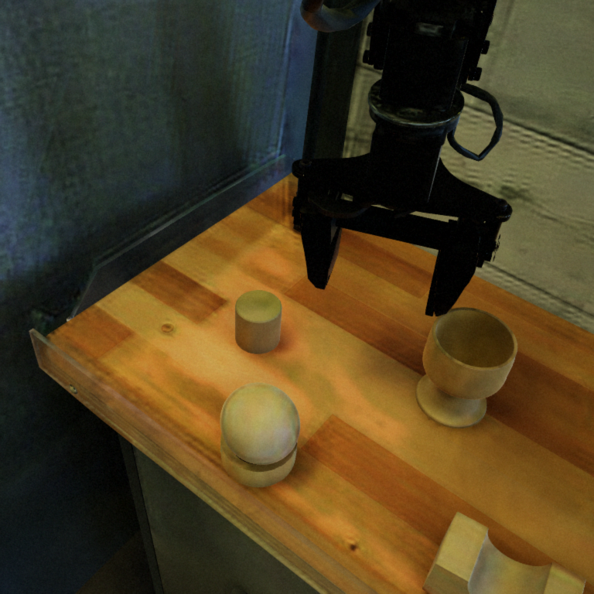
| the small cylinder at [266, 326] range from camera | 38.0 cm |
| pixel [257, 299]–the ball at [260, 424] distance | 10.3 cm |
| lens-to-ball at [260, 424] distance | 30.6 cm |
